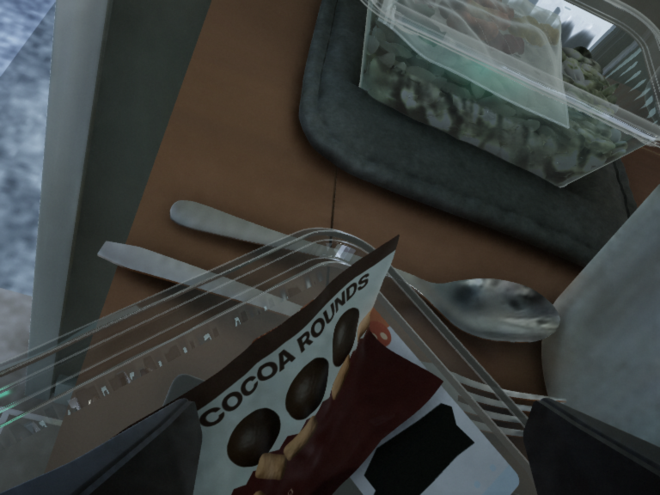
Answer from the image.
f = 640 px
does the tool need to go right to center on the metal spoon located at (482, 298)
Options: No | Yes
Yes
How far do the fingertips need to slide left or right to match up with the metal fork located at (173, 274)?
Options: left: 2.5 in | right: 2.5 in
left: 2.5 in
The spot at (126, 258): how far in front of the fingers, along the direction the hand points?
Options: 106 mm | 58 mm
106 mm
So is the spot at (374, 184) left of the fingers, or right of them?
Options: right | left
right
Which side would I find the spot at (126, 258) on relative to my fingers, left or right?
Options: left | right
left
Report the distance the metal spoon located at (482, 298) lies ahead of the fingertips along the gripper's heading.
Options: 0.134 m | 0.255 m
0.134 m
